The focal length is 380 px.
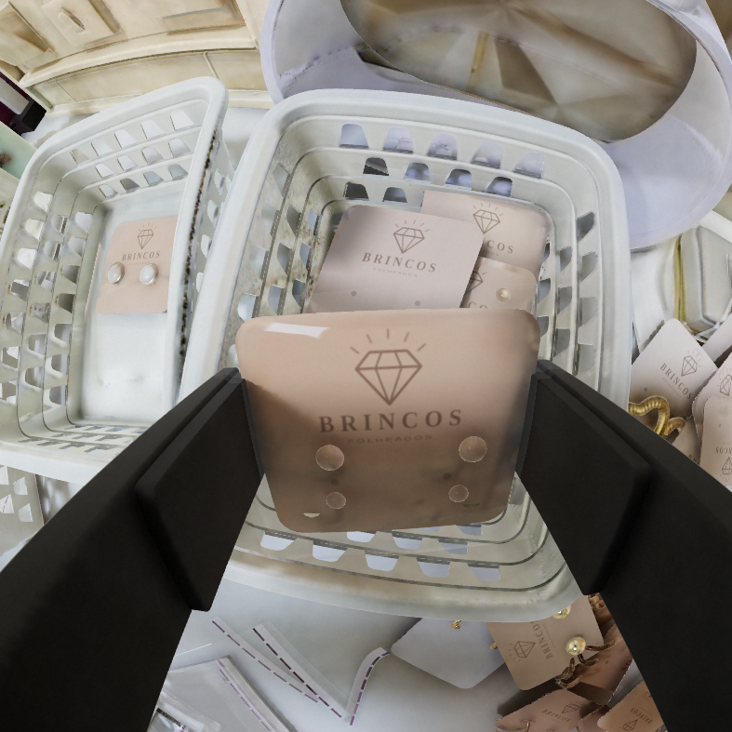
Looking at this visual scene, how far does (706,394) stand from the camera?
11.9 centimetres

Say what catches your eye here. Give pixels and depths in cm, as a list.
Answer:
- white basket [121,397]: 15.9 cm
- clear plastic bag [227,714]: 12.6 cm
- pink-beige earring card [731,432]: 11.6 cm

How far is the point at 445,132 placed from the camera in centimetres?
10.9

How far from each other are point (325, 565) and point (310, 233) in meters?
0.121

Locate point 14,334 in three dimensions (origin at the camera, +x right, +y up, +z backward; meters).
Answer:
(-0.165, 0.019, -0.123)

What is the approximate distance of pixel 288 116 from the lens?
0.351 ft

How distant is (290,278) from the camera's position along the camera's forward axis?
0.440 ft

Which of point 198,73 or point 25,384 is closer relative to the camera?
point 25,384

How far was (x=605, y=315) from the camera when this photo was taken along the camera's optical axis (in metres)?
0.096

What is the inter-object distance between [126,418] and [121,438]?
0.113ft

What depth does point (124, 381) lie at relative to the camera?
0.524 ft

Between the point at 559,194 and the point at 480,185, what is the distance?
0.031 meters

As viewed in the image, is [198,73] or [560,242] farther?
[198,73]

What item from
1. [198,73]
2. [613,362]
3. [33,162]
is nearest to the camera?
[613,362]

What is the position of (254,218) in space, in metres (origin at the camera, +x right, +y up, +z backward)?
(-0.034, 0.045, -0.106)

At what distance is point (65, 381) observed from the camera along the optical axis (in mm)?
153

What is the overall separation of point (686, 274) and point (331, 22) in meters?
0.208

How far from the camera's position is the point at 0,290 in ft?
0.372
